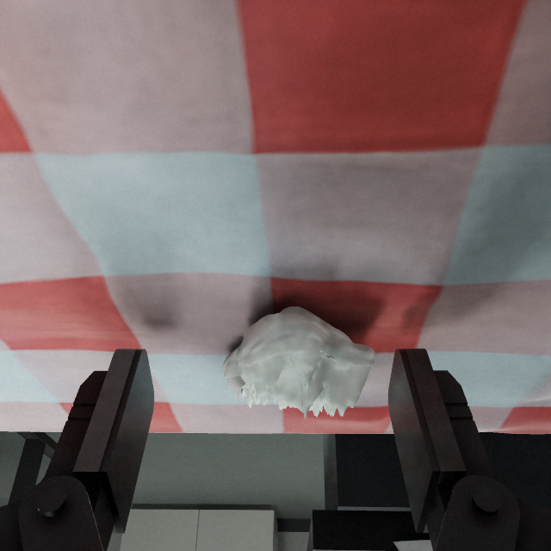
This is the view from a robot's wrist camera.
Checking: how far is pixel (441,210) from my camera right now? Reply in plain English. The depth of pixel (441,210) is 0.112 m.
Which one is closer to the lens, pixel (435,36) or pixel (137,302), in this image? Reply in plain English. In this photo, of pixel (435,36) and pixel (137,302), the one closer to the camera is pixel (435,36).
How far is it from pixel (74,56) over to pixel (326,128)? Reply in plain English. The estimated distance from pixel (326,128) to pixel (74,56) is 0.042 m.
